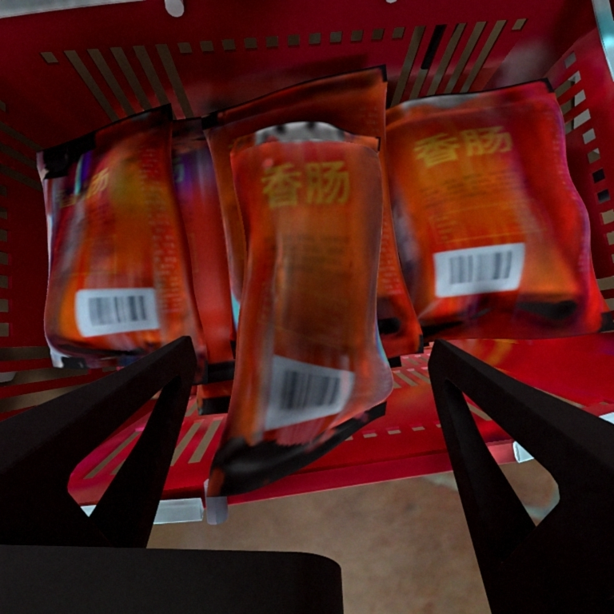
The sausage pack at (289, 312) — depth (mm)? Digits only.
121

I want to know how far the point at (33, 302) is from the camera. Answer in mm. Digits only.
184

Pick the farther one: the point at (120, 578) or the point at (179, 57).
point at (179, 57)

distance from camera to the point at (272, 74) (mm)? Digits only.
211

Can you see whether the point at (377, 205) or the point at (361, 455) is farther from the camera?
point at (361, 455)

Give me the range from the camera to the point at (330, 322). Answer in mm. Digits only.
124

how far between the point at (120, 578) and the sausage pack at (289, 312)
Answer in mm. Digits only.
91

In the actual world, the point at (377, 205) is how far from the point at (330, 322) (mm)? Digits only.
51

